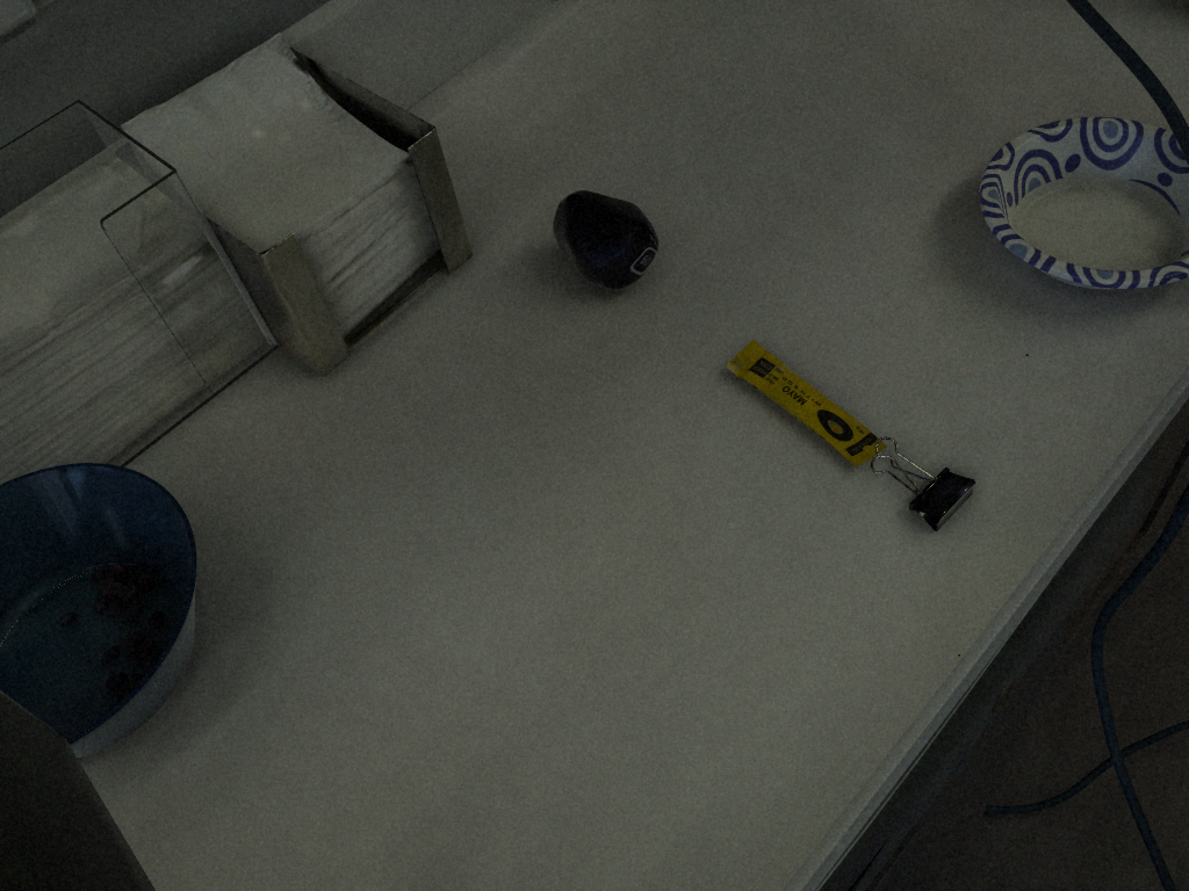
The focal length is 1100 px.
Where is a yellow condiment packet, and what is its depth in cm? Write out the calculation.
Position in the image: (802, 397)
Endpoints: (738, 352), (872, 457)
Span in pixels = √((872 − 738)² + (457 − 352)²) = 170 px
Physical span ≈ 10.6 cm
Distance = focal length × physical span / span in pixels = 1100 × 10.6 / 170 = 68.6 cm
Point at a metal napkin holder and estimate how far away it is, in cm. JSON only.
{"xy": [289, 289], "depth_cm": 65.9}
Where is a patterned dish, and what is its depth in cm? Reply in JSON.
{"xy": [1097, 190], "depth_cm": 73.0}
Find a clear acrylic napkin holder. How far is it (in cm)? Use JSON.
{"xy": [155, 226], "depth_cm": 62.6}
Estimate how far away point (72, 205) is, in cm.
67.1
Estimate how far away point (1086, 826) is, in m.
1.31
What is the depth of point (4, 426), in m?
0.63
